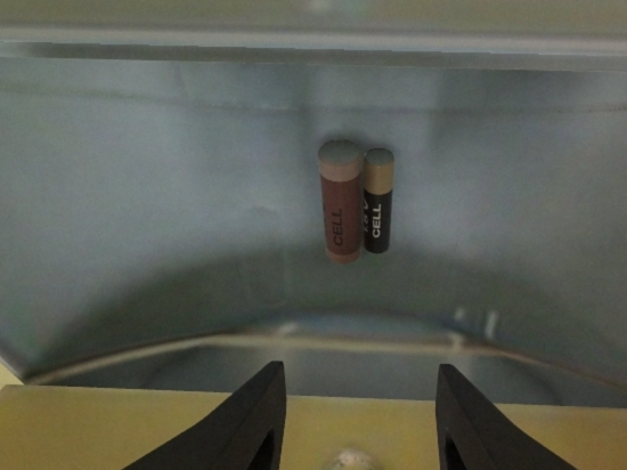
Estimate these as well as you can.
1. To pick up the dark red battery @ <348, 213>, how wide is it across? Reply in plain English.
I'd say 1.4 cm.
